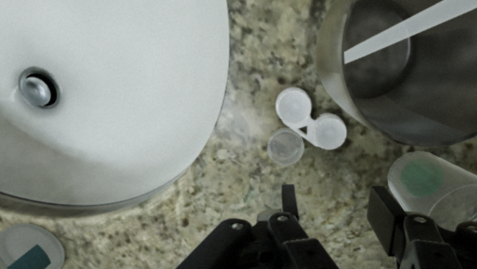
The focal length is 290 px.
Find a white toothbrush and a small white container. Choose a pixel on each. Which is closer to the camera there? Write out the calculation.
White toothbrush: pixel (447, 12), depth ~ 12.5 cm
Small white container: pixel (320, 136), depth ~ 22.8 cm
Comparison: 12.5 < 22.8
Closer to the camera: white toothbrush
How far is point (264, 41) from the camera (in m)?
0.211
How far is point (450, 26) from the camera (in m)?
0.166
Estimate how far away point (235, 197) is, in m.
0.255
